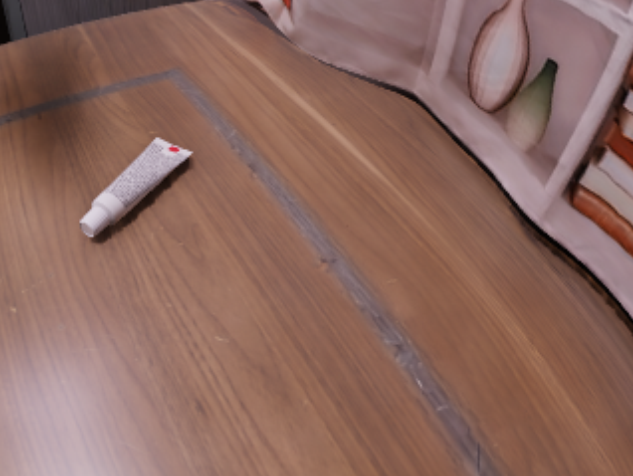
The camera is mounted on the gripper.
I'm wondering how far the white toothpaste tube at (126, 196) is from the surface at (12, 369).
152 mm
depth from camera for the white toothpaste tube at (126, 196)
323 mm
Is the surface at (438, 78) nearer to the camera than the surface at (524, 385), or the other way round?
the surface at (524, 385)
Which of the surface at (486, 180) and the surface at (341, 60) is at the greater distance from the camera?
the surface at (341, 60)
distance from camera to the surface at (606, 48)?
296 mm
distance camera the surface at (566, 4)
317 mm
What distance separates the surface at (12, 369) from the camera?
234 mm
